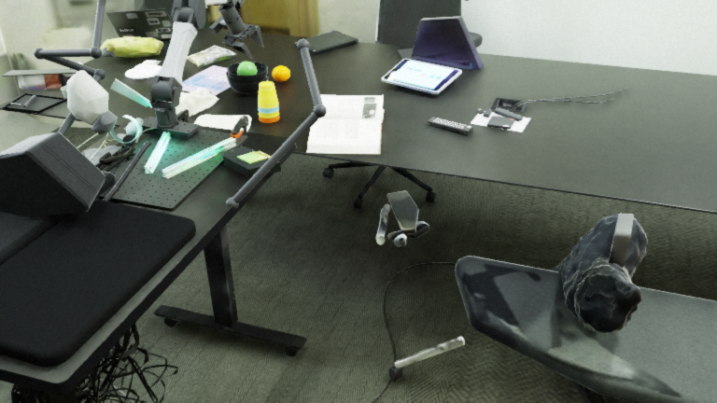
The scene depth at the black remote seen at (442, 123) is eight feet.
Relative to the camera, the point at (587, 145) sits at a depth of eight feet.
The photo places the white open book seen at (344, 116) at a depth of eight feet.
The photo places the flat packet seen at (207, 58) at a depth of ten feet.
